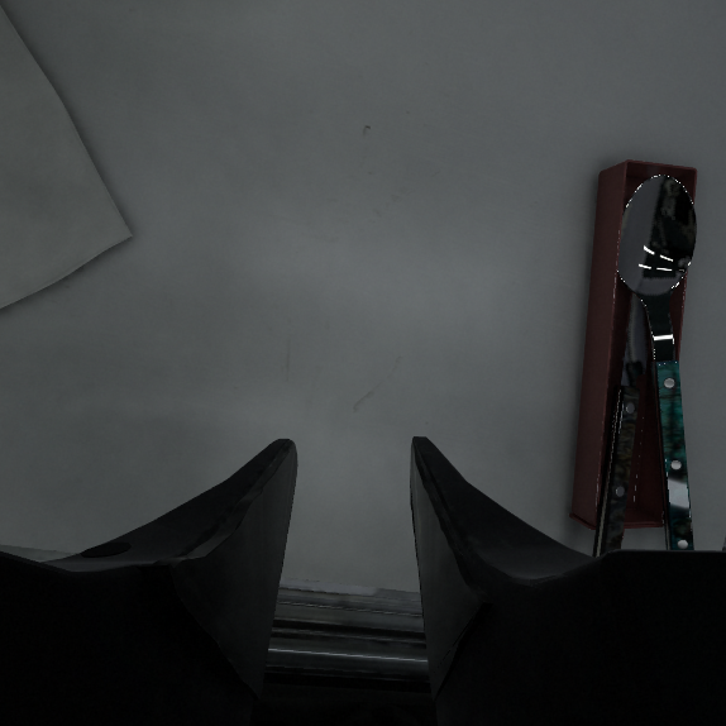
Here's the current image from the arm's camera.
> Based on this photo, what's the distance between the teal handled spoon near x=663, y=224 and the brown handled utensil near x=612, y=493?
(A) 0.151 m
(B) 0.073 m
(A) 0.151 m
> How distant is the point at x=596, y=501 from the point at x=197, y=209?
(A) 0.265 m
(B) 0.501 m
(A) 0.265 m
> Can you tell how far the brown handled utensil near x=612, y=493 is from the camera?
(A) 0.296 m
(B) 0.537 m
(A) 0.296 m
